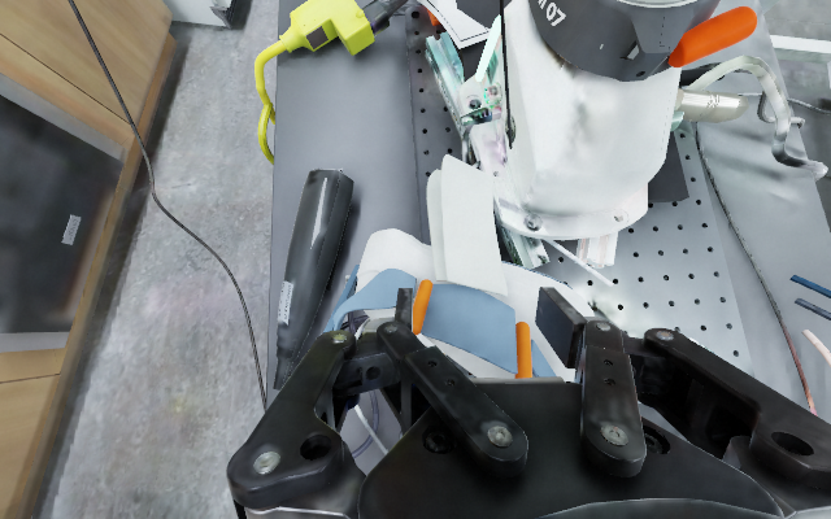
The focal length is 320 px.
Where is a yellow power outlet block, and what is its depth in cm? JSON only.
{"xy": [338, 16], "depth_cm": 35.5}
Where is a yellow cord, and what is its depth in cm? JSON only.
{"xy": [270, 158], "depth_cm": 45.7}
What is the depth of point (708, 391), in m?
0.096
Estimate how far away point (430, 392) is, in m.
0.084
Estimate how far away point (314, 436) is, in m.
0.075
